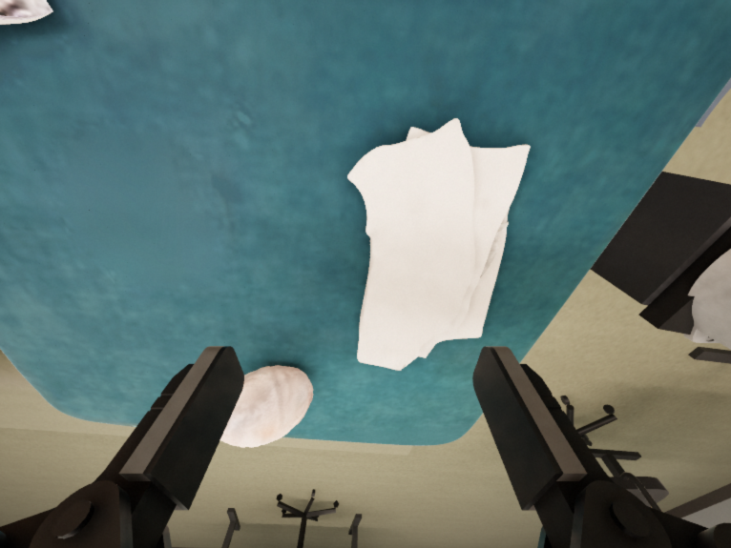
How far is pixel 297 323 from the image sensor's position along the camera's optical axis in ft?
1.05

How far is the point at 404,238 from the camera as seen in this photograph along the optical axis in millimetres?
233

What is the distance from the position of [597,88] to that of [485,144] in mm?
85

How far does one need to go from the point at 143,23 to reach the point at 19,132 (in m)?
0.15

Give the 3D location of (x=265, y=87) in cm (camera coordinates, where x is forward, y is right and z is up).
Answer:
(19.2, -7.6, 14.1)

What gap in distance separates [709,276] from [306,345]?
447 millimetres

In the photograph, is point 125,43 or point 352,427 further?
point 352,427

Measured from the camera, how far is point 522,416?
0.213ft

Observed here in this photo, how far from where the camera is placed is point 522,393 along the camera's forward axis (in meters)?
0.07

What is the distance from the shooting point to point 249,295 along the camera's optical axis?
297mm

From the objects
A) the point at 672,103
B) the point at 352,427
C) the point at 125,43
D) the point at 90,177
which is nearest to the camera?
the point at 125,43

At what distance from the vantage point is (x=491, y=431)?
0.08 meters

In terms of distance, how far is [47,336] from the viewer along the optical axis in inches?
12.97

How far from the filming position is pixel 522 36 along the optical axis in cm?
17.8

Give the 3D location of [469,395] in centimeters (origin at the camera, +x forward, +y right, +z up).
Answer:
(40.5, 16.4, -19.3)

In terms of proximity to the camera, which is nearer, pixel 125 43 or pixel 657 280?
pixel 125 43

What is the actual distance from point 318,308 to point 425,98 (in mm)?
233
